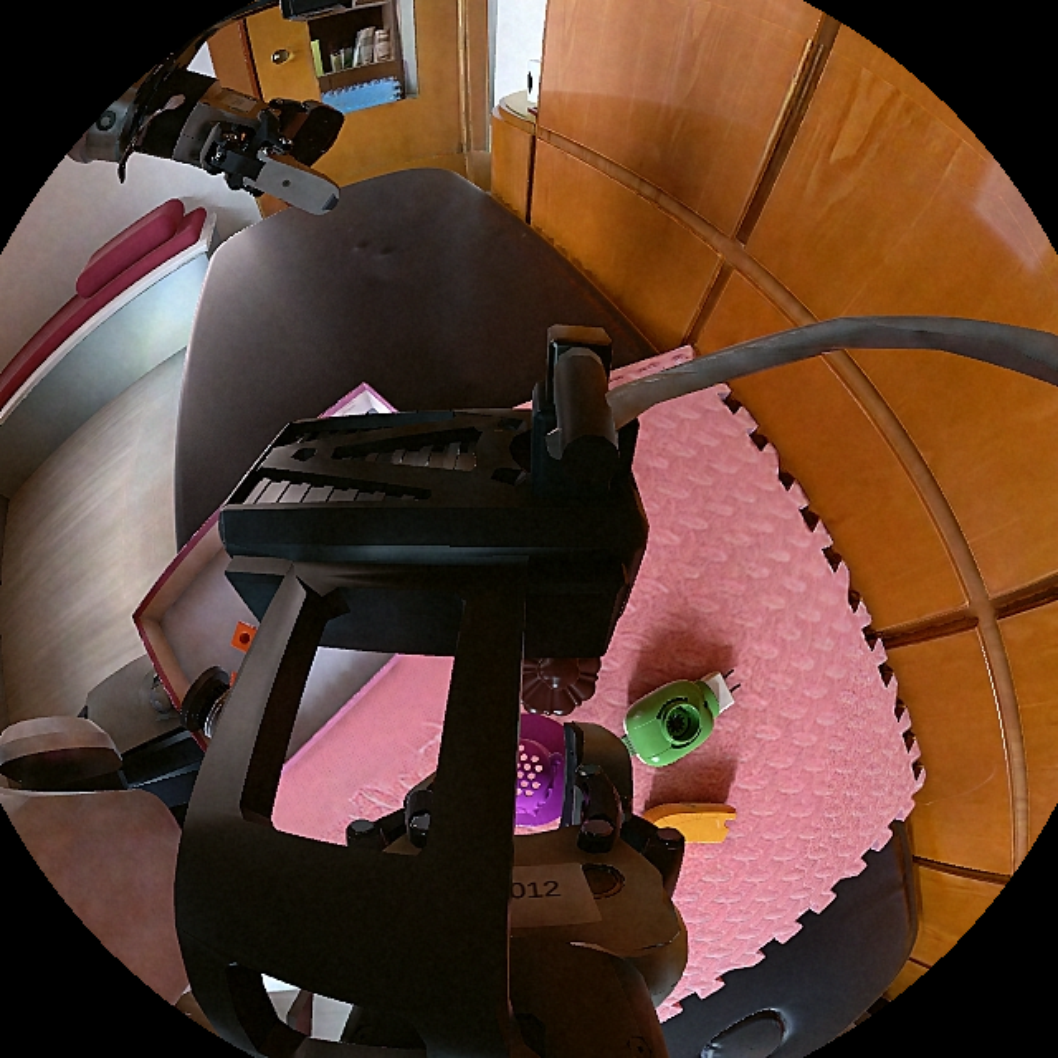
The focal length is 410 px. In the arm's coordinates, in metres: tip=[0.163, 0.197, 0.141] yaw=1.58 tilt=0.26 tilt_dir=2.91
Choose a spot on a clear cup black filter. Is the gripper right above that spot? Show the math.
Clear cup black filter: pixel (199, 691)
Where the gripper would land: (512, 729)
Error right in the image ≈ -0.221 m
Error up in the image ≈ 0.006 m
Image right, in the arm's axes = (cos(yaw), sin(yaw)) = (cos(1.58), sin(1.58)) = (-0.009, 1.000)
Image up, in the arm's axes = (-sin(yaw), cos(yaw)) = (-1.000, -0.009)
Move = error right · image right + error up · image up = -0.221 · (-0.009, 1.000) + 0.006 · (-1.000, -0.009) = (-0.004, -0.221) m
New position = tip + move = (0.163, 0.197) + (-0.004, -0.221) = (0.159, -0.024) m
Length of the move = √((-0.004)² + (-0.221)²) = 0.221 m
Lined up (within 0.02 m)? 0.221 ≥ 0.02, so no
